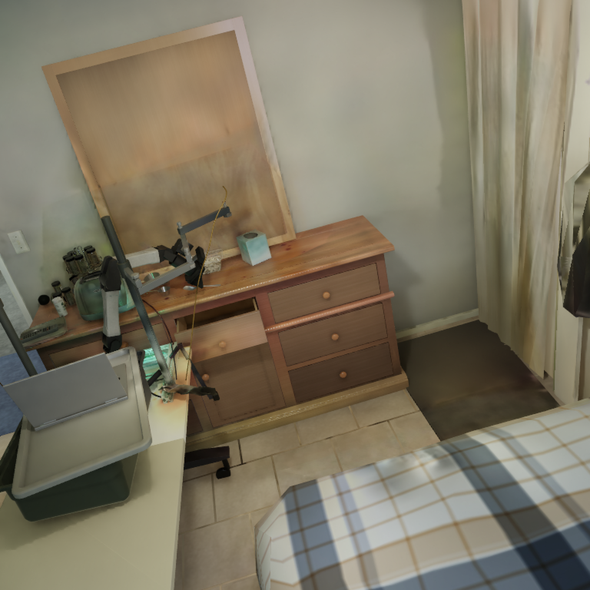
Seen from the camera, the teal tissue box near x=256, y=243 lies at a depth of 2.73 m.
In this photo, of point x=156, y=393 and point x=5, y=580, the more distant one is point x=156, y=393.
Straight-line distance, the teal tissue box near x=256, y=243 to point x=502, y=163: 1.24 m.
